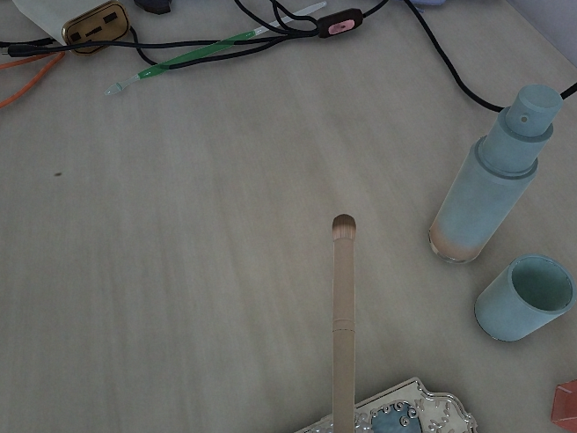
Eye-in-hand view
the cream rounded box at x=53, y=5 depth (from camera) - 36.2 cm
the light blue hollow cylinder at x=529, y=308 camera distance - 16.1 cm
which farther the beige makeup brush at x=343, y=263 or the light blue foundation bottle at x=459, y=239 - the light blue foundation bottle
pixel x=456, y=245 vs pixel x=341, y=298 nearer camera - pixel x=341, y=298
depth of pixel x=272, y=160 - 28.9 cm
